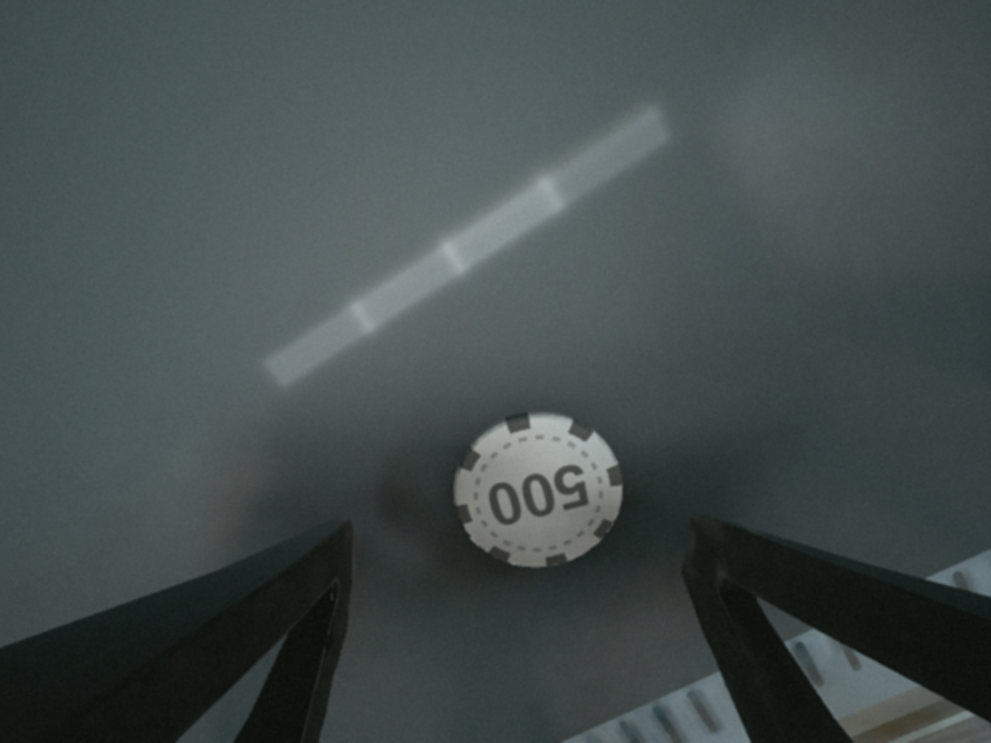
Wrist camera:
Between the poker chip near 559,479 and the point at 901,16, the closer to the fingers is the poker chip near 559,479.
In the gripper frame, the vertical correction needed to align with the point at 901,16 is 103 mm up.
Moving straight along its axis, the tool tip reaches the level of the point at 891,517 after 14 mm.
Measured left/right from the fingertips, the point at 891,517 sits 92 mm to the right.
